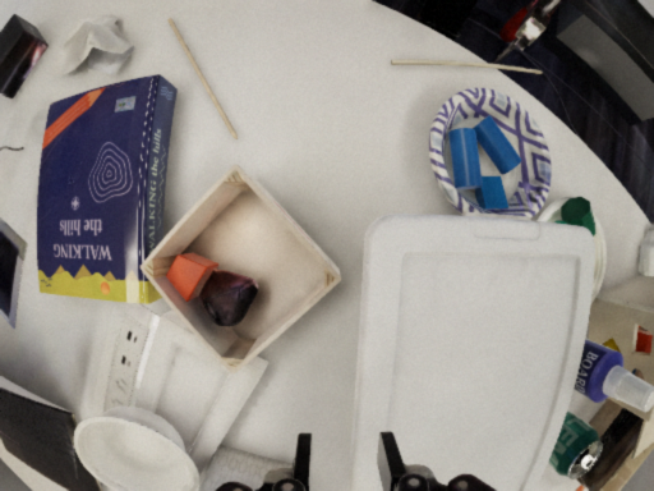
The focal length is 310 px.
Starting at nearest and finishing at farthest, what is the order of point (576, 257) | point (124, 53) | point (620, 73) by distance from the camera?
point (576, 257) < point (124, 53) < point (620, 73)

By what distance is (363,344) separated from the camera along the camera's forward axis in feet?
0.63

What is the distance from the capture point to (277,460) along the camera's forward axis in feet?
1.03

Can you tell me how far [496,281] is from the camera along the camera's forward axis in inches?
7.65

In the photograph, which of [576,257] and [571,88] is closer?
[576,257]

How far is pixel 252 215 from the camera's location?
0.30 m

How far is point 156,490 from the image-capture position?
26.1 cm

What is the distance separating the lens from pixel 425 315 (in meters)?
0.20

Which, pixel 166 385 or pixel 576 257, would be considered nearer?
pixel 576 257

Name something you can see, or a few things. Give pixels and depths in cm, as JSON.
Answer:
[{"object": "wooden box", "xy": [279, 257], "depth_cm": 30.5}, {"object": "blue cylinder", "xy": [496, 140], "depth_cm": 27.5}, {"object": "white bowl", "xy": [111, 439], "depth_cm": 27.4}, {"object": "blue block", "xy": [492, 186], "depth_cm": 28.9}]

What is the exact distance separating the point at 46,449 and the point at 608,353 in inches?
32.22

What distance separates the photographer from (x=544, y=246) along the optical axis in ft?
0.62

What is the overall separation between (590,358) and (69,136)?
586 mm

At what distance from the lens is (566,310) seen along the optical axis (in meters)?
0.20

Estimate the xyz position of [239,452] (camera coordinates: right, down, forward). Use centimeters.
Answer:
(-10.8, 25.4, 31.1)

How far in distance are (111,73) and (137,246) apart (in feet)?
0.83

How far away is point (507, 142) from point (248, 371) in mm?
357

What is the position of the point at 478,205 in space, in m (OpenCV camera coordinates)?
(0.160, -0.042, 0.298)
